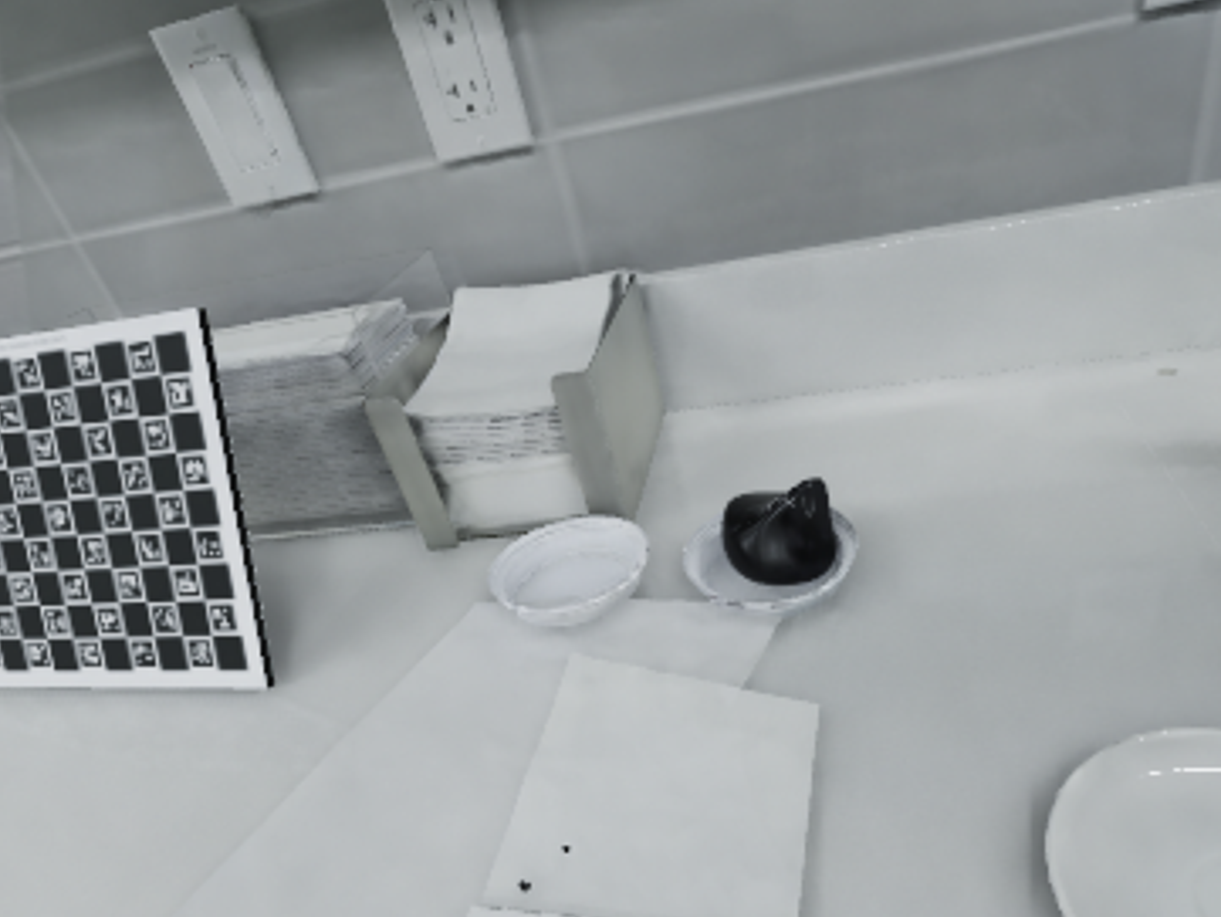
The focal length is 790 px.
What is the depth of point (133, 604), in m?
0.452
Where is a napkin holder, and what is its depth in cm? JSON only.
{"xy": [624, 411], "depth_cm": 50.0}
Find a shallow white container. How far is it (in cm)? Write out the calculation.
Position in the image: (624, 546)
Edges: (490, 571), (638, 571)
Size in the image = 638 - 490 = 148 px
Actual size ≈ 8.6 cm
Depth = focal length * actual size / size in the image = 790 * 8.6 / 148 = 45.9 cm
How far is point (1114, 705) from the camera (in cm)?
32.1
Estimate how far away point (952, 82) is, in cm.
48.7
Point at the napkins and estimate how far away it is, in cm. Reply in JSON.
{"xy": [532, 343], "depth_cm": 52.9}
